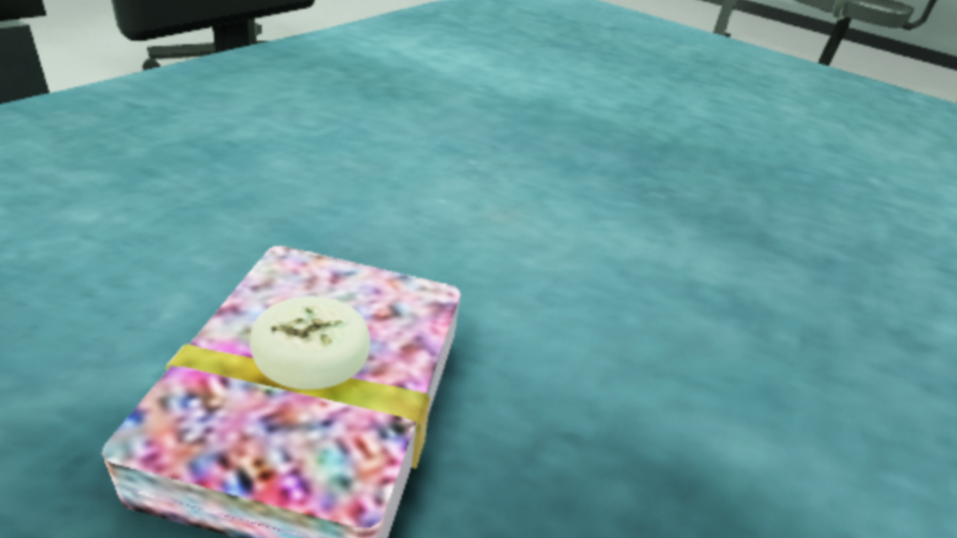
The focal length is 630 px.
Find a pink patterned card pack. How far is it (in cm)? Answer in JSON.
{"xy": [181, 448], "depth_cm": 12.4}
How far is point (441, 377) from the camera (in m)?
0.175
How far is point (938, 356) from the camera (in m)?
0.224
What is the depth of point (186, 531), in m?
0.128
